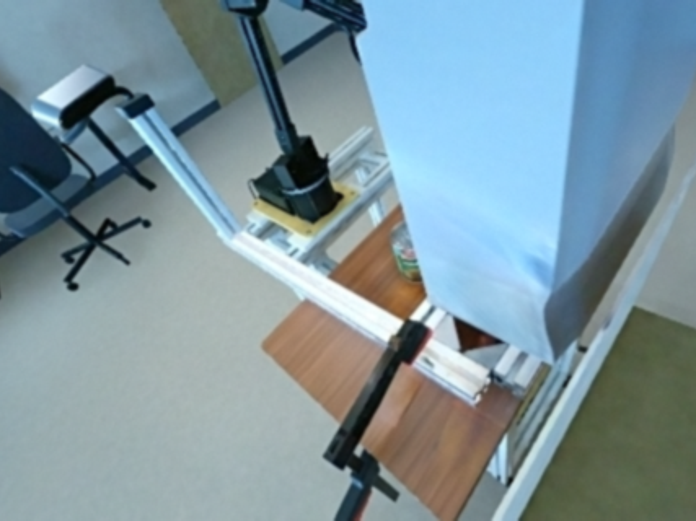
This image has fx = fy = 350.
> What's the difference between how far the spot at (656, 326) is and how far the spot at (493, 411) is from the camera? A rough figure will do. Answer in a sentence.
Measured from the camera, the spot at (656, 326) sits behind the spot at (493, 411) by 14 centimetres.
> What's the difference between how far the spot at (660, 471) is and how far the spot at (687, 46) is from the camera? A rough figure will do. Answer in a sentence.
Measured from the camera, the spot at (660, 471) sits behind the spot at (687, 46) by 15 centimetres.
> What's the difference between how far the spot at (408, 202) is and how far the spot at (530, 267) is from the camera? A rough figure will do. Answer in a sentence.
Measured from the camera, the spot at (408, 202) sits behind the spot at (530, 267) by 5 centimetres.
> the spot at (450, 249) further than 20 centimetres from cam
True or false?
true
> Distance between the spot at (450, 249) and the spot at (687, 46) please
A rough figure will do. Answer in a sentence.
distance from the spot at (450, 249) to the spot at (687, 46) is roughly 26 centimetres
